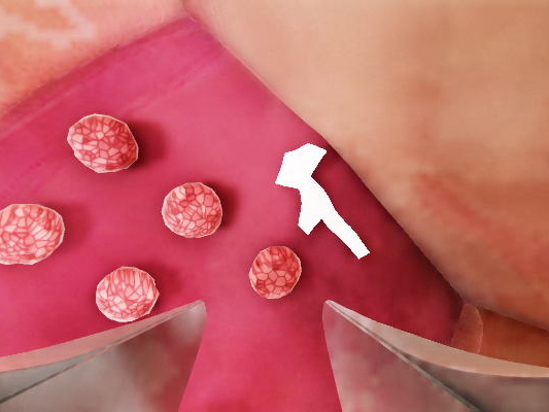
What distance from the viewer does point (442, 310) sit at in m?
0.16

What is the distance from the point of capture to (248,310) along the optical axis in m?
0.15

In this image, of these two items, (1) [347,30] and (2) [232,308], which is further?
(2) [232,308]

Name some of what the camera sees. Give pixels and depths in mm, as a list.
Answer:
- white scrap [303, 160]: 129 mm

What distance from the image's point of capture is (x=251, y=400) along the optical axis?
0.16 metres

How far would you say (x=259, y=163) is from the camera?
0.471ft

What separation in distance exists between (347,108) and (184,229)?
9.5 centimetres

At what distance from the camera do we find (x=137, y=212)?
13.4 cm

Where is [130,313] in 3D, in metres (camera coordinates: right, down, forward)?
(-0.071, 0.053, 0.123)

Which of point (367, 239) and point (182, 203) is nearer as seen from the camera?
point (182, 203)

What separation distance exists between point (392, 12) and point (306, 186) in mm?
83

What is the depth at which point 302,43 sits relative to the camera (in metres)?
0.10

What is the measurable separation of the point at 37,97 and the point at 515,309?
0.865 feet

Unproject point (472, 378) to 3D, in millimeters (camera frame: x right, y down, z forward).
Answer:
(24, 21, 30)

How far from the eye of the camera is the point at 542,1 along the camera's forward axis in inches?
1.72

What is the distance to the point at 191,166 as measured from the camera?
0.452 feet

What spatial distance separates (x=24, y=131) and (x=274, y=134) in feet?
0.40

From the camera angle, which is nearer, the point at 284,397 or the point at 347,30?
the point at 347,30
